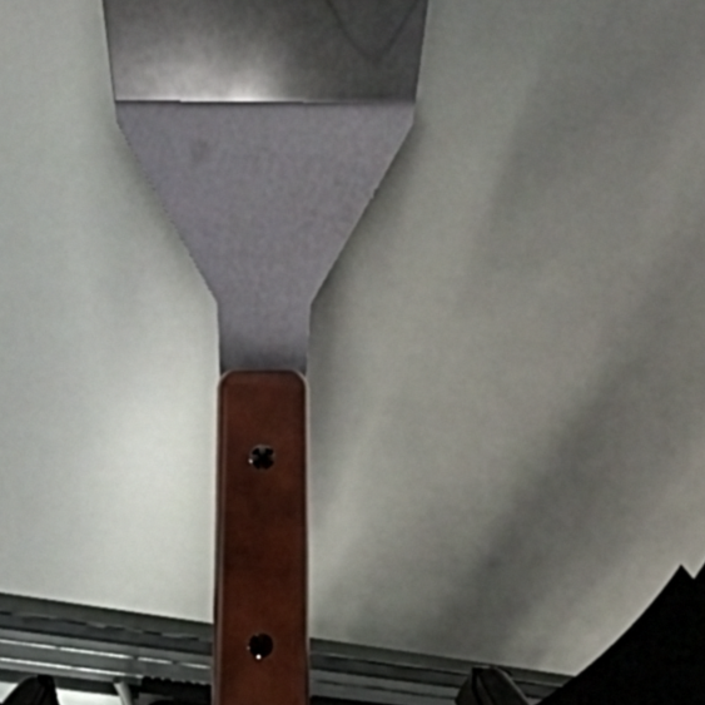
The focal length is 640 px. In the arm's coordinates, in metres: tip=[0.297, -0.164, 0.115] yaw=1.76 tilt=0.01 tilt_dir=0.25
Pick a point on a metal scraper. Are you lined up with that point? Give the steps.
Metal scraper: pixel (200, 100)
Where the gripper would land: (262, 548)
Offset right in the image ≈ -0.014 m
Offset up in the image ≈ 0.082 m
Image right, in the arm's axes = (cos(yaw), sin(yaw)) = (cos(1.76), sin(1.76)) = (-0.188, 0.982)
Image up, in the arm's axes = (-sin(yaw), cos(yaw)) = (-0.982, -0.188)
Move = offset right * image right + offset up * image up = -0.014 * (-0.188, 0.982) + 0.082 * (-0.982, -0.188) = (-0.078, -0.029) m
New position = tip + move = (0.297, -0.164) + (-0.078, -0.029) = (0.219, -0.193) m
Length of the move = sqrt((-0.078)^2 + (-0.029)^2) = 0.083 m
Lined up (within 0.02 m)? 0.083 >= 0.02, so no
